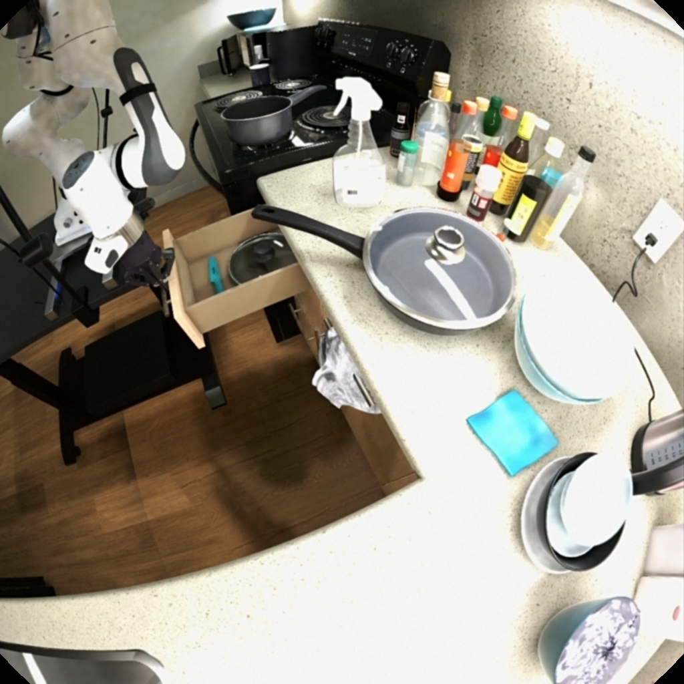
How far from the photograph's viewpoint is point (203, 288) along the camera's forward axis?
74.6cm

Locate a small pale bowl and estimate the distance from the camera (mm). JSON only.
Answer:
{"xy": [588, 498], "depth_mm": 329}

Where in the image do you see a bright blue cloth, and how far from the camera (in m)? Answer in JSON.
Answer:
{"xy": [512, 422], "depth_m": 0.422}

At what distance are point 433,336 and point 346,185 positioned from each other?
0.352 meters

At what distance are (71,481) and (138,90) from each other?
172.9 centimetres

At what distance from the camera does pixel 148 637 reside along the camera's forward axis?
0.263 m

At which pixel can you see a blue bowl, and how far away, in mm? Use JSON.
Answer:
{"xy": [553, 632], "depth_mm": 228}

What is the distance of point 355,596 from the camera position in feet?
1.055

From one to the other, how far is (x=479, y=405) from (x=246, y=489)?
3.452 ft

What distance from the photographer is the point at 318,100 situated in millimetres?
913

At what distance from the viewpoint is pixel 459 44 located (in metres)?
0.561

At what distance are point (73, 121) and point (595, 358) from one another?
268.2cm

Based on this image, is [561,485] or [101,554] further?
[101,554]

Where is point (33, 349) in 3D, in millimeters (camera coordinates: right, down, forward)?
(-2123, 48, 1459)

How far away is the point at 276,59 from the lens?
102.4 centimetres

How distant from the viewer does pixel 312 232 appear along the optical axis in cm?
52.0

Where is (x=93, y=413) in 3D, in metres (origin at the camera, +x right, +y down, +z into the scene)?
(-1.131, 0.324, 1.121)

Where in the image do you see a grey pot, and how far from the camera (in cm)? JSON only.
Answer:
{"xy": [249, 117], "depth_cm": 75.9}

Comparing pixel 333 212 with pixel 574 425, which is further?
pixel 333 212

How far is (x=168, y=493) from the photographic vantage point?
1.128m

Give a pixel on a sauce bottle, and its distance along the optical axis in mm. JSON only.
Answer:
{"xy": [459, 160], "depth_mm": 572}

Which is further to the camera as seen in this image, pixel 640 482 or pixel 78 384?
pixel 78 384
